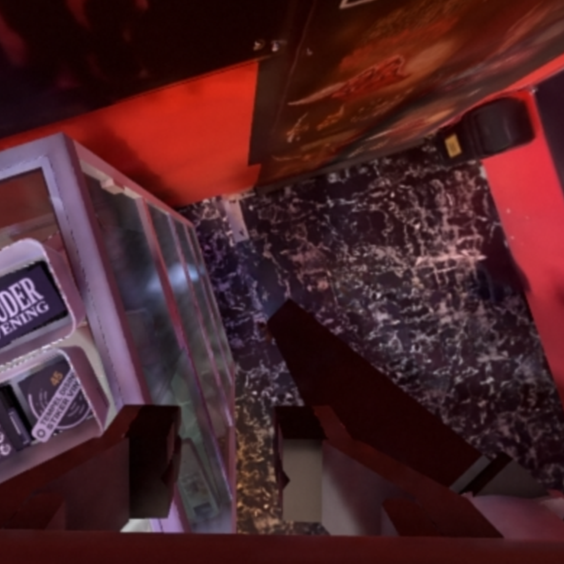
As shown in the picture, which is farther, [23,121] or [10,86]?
[23,121]

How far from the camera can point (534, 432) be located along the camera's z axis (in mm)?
1553

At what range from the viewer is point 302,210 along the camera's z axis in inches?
50.25

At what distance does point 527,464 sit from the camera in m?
1.56

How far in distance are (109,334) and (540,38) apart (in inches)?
36.06

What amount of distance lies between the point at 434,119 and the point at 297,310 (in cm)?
76.0

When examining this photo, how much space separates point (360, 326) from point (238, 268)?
0.56 metres

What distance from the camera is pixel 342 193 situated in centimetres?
129.9

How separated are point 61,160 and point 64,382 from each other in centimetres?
20.0

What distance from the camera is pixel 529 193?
1.27m

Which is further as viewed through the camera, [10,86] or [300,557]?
[10,86]

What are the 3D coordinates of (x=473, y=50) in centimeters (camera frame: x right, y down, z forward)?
(32.2, -42.3, 59.2)

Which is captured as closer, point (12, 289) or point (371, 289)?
point (12, 289)

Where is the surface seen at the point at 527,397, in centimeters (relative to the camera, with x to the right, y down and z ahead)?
(95.0, 45.2, 153.1)

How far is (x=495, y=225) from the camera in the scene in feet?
4.68

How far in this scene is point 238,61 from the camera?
1.196ft

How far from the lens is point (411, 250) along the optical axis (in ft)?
4.51
